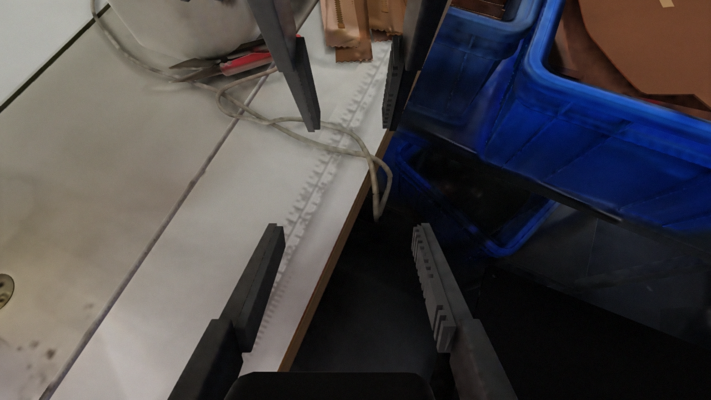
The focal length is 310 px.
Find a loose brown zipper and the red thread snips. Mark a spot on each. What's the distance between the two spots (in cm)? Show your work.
Loose brown zipper: at (338, 26), depth ≈ 26.7 cm
Red thread snips: at (249, 61), depth ≈ 24.9 cm
Difference in the image plane ≈ 8.1 cm
Depth difference = 26.7 - 24.9 = 1.8 cm
Straight-line distance = √(difference in the image plane² + depth difference²) = √(8.1² + 1.8²) = 8.3 cm
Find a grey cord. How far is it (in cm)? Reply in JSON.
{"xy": [366, 153], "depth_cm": 21.9}
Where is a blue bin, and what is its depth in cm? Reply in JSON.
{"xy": [666, 146], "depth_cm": 34.6}
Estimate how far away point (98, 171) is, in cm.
22.2
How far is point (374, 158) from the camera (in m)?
0.222
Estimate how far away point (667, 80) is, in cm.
33.6
